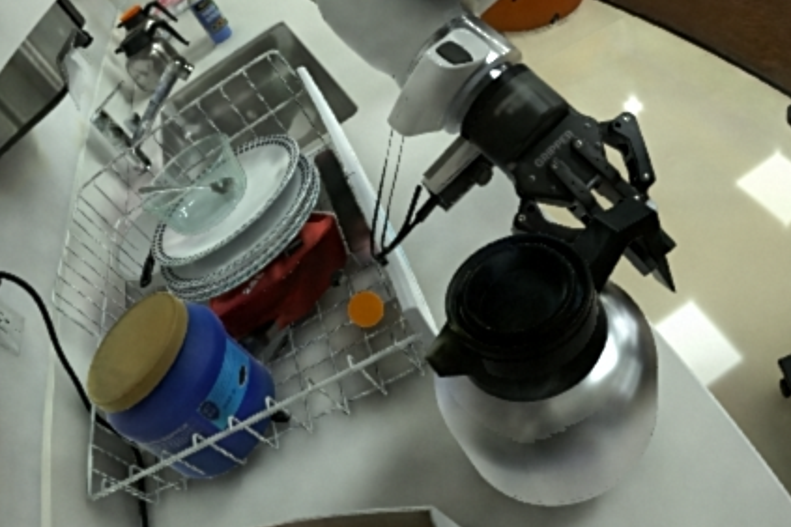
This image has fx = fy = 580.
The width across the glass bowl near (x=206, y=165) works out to 0.136 m.
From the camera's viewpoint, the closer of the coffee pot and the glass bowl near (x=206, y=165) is the coffee pot.
